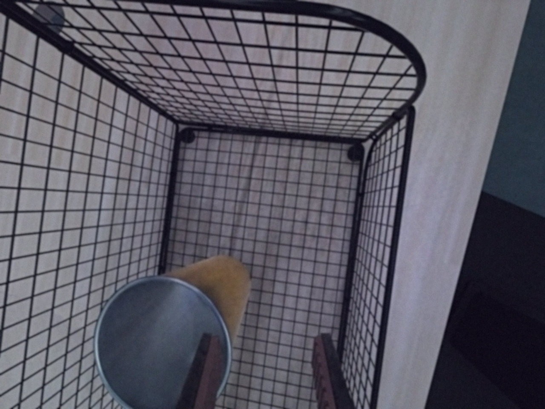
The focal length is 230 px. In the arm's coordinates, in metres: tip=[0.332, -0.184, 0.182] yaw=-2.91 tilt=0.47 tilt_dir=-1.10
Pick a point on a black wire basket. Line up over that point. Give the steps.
Black wire basket: at (379, 27)
Going straight down, the gripper lands at: (285, 265)
Offset right in the image ≈ 0.042 m
Offset up in the image ≈ 0.127 m
Image right, in the arm's axes = (cos(yaw), sin(yaw)) = (cos(-2.91), sin(-2.91)) = (-0.973, -0.230)
Image up, in the arm's axes = (-sin(yaw), cos(yaw)) = (0.230, -0.973)
Move = offset right × image right + offset up × image up = 0.042 × (-0.973, -0.230) + 0.127 × (0.230, -0.973) = (-0.012, -0.133) m
Goal = tip + move = (0.332, -0.184) + (-0.012, -0.133) = (0.320, -0.317) m
Distance to move = √((-0.012)² + (-0.133)²) = 0.134 m
Lined up before the move (within 0.02 m)? 0.134 ≥ 0.02, so no
